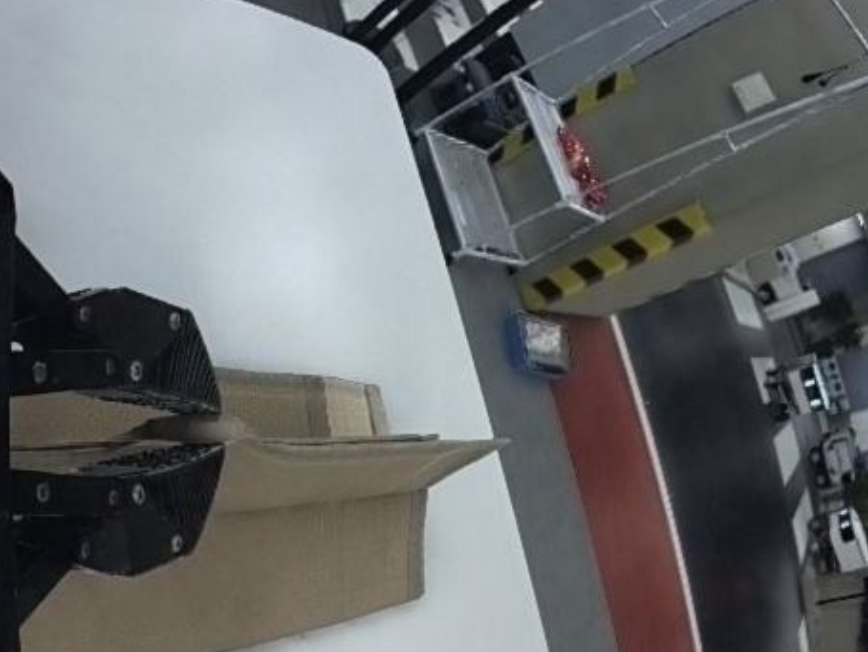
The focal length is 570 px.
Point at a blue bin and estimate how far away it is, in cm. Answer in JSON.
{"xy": [543, 341], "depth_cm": 206.1}
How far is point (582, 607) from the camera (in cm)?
194.2
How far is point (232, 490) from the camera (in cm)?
25.0
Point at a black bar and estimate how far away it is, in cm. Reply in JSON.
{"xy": [515, 8], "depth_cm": 156.3}
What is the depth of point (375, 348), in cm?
44.1
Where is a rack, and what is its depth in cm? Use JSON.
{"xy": [469, 209], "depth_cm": 201.1}
